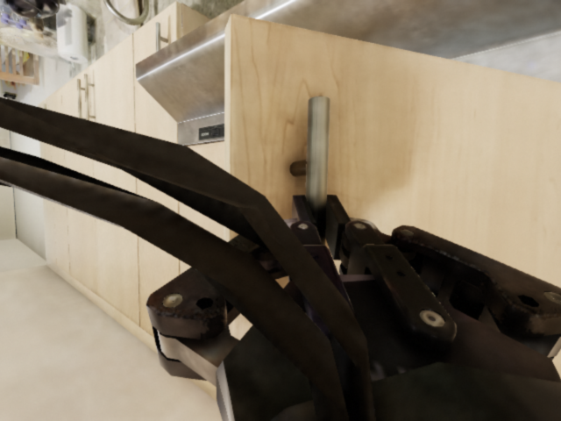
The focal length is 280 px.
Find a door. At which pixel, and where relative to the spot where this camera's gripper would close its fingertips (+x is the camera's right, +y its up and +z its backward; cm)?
[77, 235], offset (-103.5, -12.4, -118.3)

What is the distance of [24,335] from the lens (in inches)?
38.32

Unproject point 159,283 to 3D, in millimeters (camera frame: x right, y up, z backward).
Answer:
(-386, -231, -873)

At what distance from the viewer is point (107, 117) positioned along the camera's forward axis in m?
1.047

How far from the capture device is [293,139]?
185mm

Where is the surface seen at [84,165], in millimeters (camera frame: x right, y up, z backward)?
(-893, 205, -1235)

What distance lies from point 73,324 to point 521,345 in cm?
138.8

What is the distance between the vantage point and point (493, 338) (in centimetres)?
7.8

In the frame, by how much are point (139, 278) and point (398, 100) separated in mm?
991

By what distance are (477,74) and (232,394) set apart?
28.8 centimetres

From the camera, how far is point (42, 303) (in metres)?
1.232

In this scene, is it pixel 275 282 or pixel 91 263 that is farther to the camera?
pixel 91 263

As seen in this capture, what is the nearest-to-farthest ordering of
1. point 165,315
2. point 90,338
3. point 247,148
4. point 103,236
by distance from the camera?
point 165,315
point 247,148
point 90,338
point 103,236

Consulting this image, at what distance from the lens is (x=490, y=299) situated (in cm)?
9.6

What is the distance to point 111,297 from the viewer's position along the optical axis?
3.673 feet

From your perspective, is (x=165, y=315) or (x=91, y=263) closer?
(x=165, y=315)

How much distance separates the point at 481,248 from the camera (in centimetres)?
26.0

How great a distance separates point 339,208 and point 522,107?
0.233m
